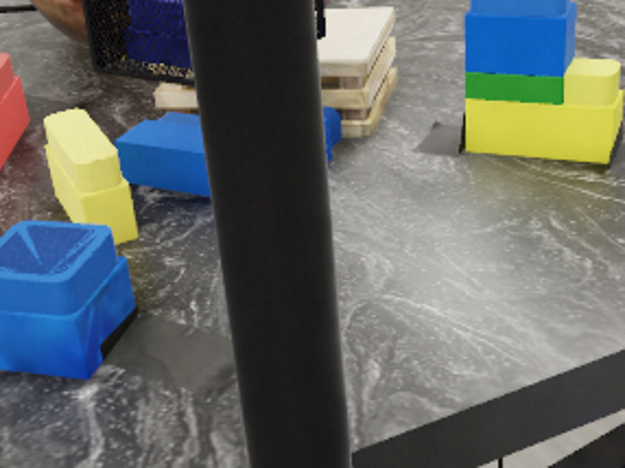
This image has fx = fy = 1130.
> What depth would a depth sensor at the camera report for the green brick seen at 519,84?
74 centimeters or so.
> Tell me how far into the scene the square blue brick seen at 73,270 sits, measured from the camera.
Looks like 56 centimeters.
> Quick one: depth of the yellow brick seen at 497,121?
76 centimeters or so.
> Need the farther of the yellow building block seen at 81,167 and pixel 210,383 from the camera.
The yellow building block seen at 81,167, it's more distant.
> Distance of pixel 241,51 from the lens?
It's roughly 29 centimeters from the lens.
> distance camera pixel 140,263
Estimated at 68 centimeters.
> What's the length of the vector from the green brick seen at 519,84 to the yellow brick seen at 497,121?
Roughly 3 centimeters in a straight line.
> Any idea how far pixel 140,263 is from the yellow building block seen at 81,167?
Roughly 7 centimeters.
